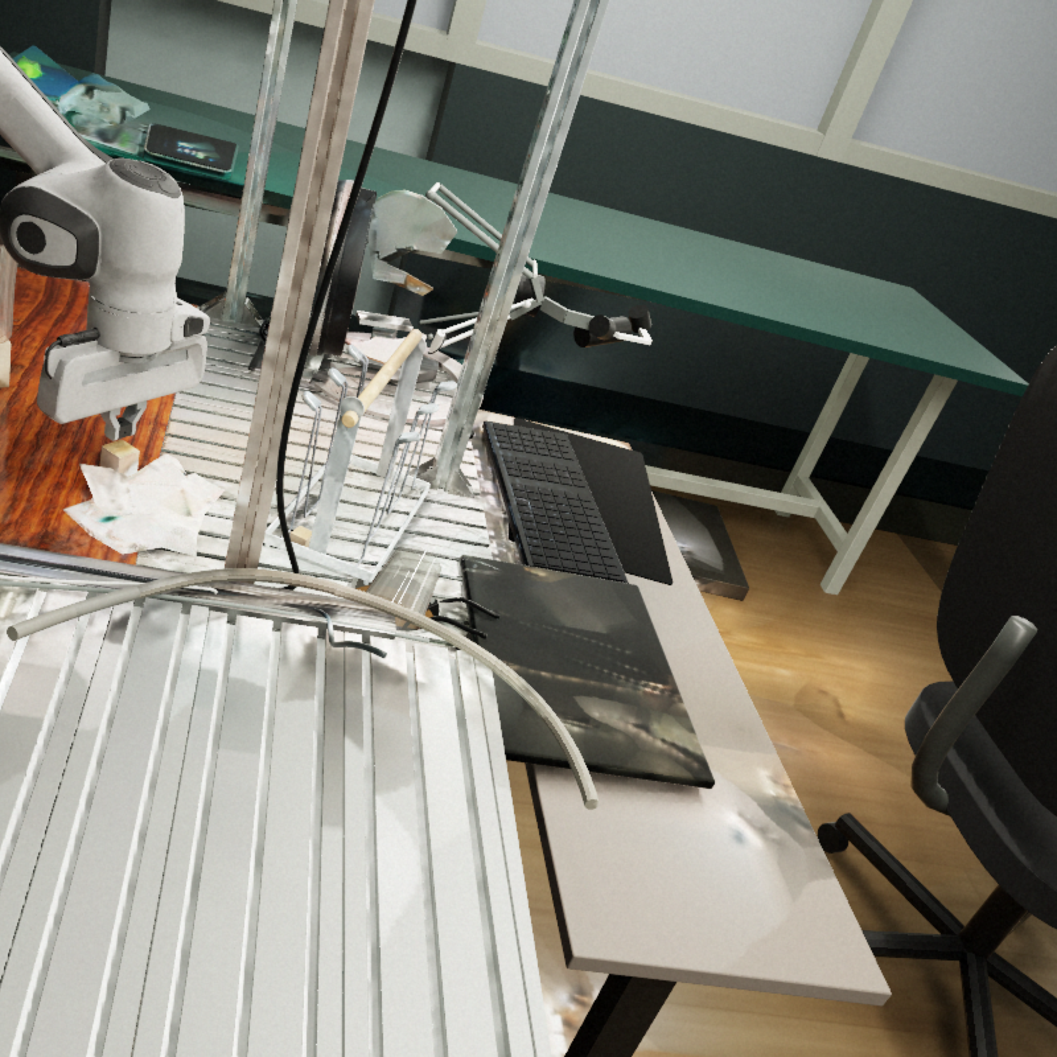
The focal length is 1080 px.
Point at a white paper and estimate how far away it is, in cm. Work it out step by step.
Position in the image: (153, 508)
Endpoints: (85, 478), (199, 527)
Span in the image = √((199 − 85)² + (527 − 478)²) = 124 px
Actual span ≈ 13.6 cm
Depth = focal length × actual span ÷ span in the image = 1080 × 13.6 ÷ 124 = 118.5 cm
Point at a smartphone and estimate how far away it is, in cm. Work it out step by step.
Position in the image: (172, 155)
Endpoints: (145, 140), (234, 162)
Span in the image = √((234 − 145)² + (162 − 140)²) = 92 px
Actual span ≈ 18.8 cm
Depth = focal length × actual span ÷ span in the image = 1080 × 18.8 ÷ 92 = 220.7 cm
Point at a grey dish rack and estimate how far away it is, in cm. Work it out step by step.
Position in the image: (330, 502)
Endpoints: (331, 568), (387, 360)
Span in the image = √((387 − 331)² + (568 − 360)²) = 215 px
Actual span ≈ 23.1 cm
Depth = focal length × actual span ÷ span in the image = 1080 × 23.1 ÷ 215 = 116.0 cm
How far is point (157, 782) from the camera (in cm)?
76.8
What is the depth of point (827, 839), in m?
2.072
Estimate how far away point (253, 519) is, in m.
0.963
